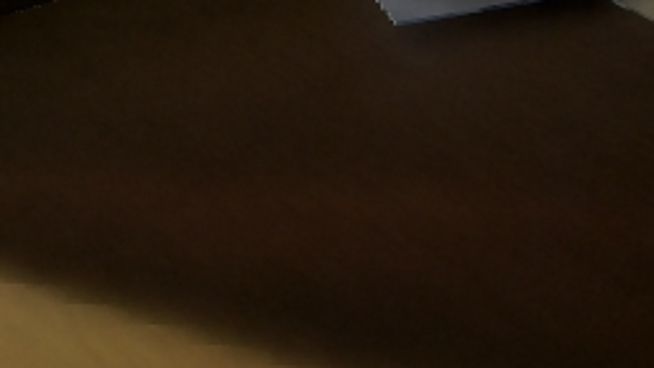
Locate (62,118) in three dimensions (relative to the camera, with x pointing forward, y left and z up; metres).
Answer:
(0.208, 0.032, 0.008)

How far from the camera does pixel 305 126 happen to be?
7.76 inches

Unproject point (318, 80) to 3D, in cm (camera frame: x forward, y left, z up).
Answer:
(20.9, 0.1, 1.3)

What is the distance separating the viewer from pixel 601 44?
0.208 metres

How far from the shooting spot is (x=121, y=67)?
221 millimetres

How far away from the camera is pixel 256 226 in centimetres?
17.6

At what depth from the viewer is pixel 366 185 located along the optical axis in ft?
0.595

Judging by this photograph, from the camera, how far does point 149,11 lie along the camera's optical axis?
0.782 feet

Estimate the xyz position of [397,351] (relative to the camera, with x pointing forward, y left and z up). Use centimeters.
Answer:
(15.1, -0.6, -1.5)

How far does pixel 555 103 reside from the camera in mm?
194

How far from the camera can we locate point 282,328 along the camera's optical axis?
157 mm

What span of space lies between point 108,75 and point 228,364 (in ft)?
0.245

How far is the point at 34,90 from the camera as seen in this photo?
0.712ft
